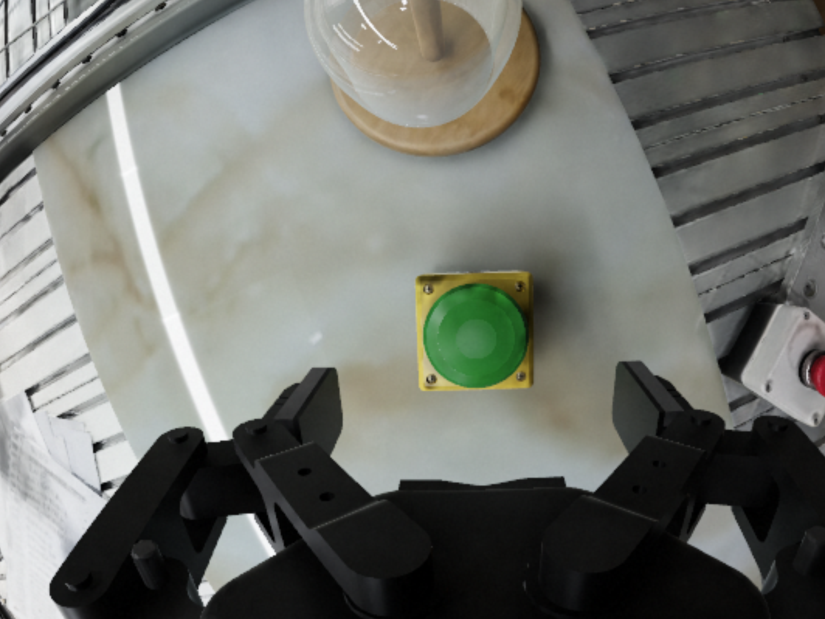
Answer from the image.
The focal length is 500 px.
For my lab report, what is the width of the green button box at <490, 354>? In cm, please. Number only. 6.9
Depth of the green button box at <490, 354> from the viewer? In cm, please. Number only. 27.2
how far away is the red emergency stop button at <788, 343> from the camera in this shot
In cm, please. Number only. 28.8
